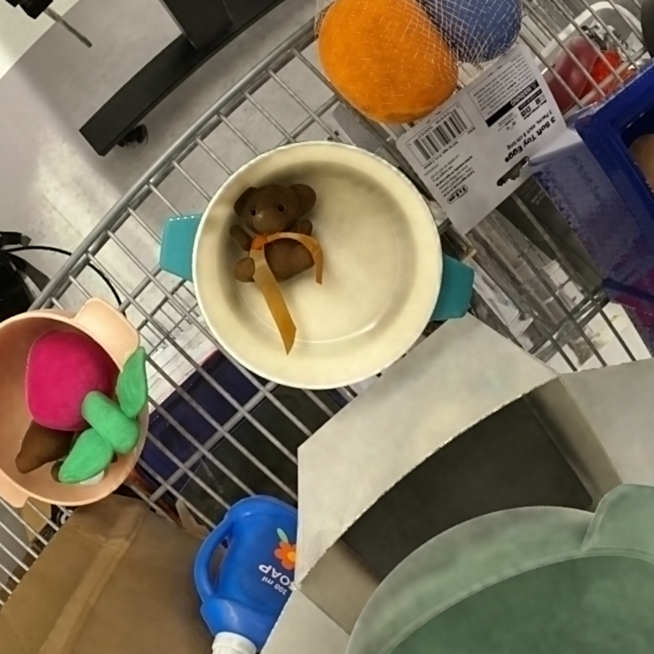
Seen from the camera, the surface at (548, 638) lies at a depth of 18 cm.
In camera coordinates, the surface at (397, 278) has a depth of 32 cm.
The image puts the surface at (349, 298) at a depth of 32 cm.
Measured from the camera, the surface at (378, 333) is 32 cm away.
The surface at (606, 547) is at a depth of 12 cm.
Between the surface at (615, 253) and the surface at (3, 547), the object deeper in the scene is the surface at (3, 547).
